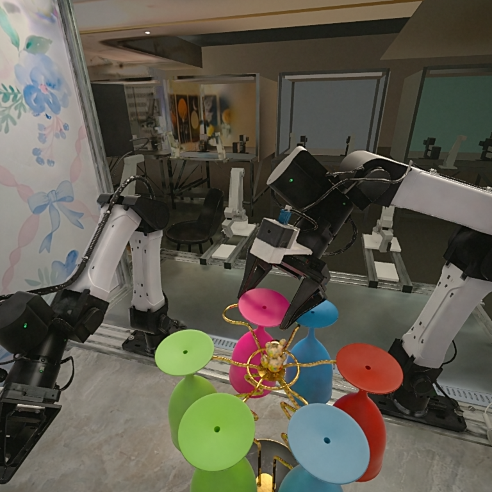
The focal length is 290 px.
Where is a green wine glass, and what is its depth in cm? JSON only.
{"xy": [218, 467], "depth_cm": 25.7}
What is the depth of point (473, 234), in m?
0.48
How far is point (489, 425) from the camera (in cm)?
55.0
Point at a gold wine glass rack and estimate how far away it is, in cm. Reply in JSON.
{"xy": [277, 349], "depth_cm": 35.0}
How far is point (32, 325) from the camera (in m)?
0.41
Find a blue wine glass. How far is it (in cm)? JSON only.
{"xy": [333, 441], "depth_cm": 27.7}
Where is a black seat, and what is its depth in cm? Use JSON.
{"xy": [207, 222], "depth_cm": 208.0}
